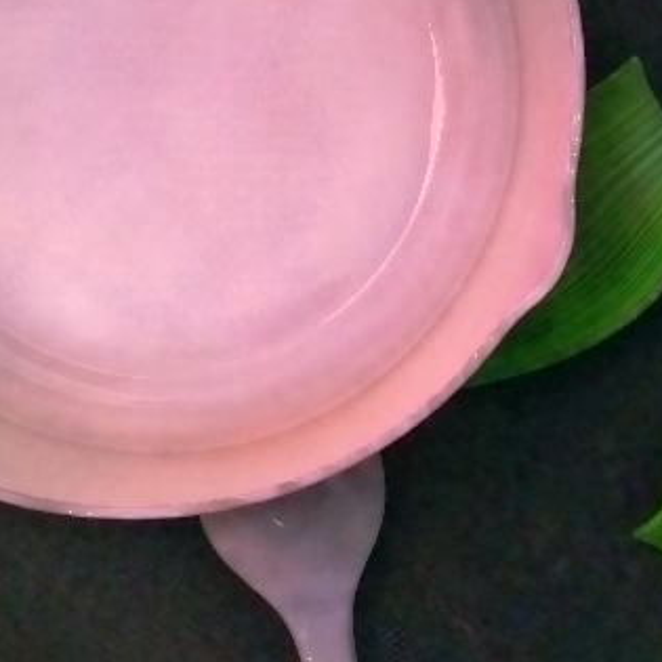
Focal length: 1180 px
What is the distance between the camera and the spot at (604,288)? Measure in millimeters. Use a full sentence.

Seen from the camera, the spot at (604,288) lies at a depth of 179 mm.

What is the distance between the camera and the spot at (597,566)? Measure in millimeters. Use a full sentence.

Seen from the camera, the spot at (597,566) lies at a depth of 189 mm.

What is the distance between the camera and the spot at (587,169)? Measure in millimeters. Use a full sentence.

Seen from the camera, the spot at (587,169) lies at a depth of 183 mm.

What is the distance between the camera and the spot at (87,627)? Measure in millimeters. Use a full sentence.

Seen from the camera, the spot at (87,627) lies at a depth of 189 mm.

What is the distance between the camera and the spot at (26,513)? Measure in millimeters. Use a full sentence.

Seen from the camera, the spot at (26,513) lies at a depth of 188 mm.

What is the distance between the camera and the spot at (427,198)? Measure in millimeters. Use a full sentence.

Seen from the camera, the spot at (427,198) lies at a depth of 182 mm.

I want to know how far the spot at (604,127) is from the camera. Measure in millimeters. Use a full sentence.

The picture puts the spot at (604,127) at a depth of 181 mm.

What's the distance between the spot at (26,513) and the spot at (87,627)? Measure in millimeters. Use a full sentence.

The 3D distance between the spot at (26,513) and the spot at (87,627) comes to 21 mm.

